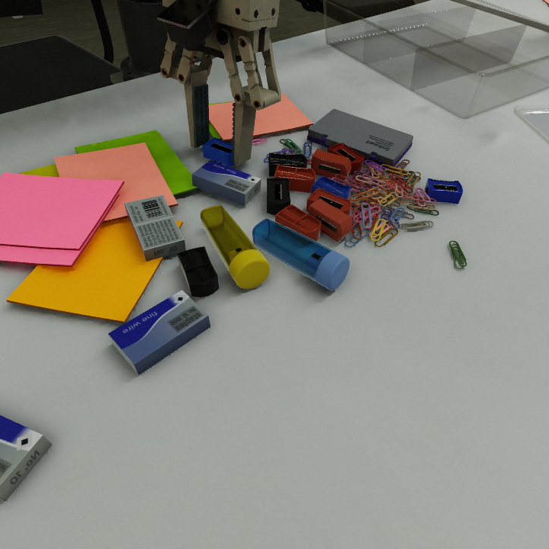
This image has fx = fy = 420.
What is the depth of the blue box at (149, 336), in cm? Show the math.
Actual size: about 5.2 cm
Endpoints: (122, 355), (197, 305)
Size in the image = sqrt((197 - 122)^2 + (355 - 305)^2) = 90 px
Depth = focal length * actual size / size in the image = 420 * 5.2 / 90 = 24.3 cm
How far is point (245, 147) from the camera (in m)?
0.39
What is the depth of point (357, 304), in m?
0.30
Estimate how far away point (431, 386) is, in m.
0.26
